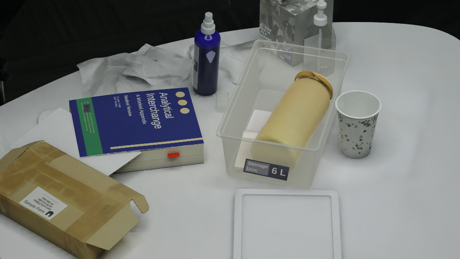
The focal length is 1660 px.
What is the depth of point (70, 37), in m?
4.78
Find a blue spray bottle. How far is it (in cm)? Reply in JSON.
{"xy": [210, 39], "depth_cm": 326.3}
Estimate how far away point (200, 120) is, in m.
3.29
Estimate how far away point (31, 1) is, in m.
4.92
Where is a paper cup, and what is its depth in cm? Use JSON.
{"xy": [361, 121], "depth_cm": 312.5}
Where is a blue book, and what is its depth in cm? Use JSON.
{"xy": [166, 112], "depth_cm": 322.9}
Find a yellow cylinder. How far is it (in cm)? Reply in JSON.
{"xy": [309, 113], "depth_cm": 317.7}
